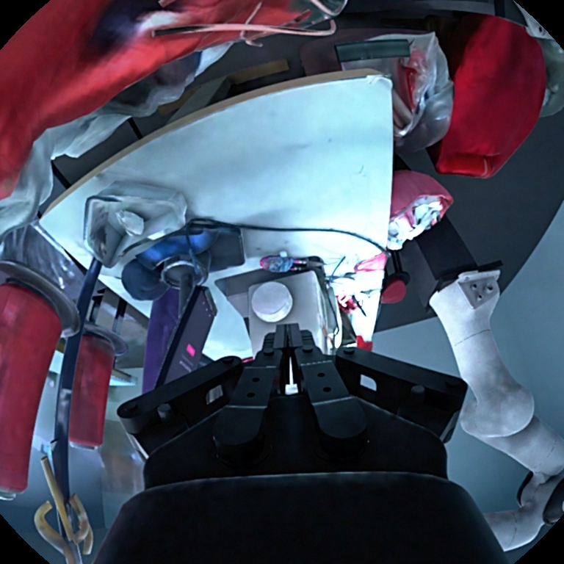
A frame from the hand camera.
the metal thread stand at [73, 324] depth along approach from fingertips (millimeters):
28
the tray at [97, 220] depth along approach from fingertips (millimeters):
123
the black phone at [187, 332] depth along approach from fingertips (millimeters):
108
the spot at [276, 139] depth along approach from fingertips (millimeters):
128
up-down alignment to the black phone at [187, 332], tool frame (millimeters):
40 down
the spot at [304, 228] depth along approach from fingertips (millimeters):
229
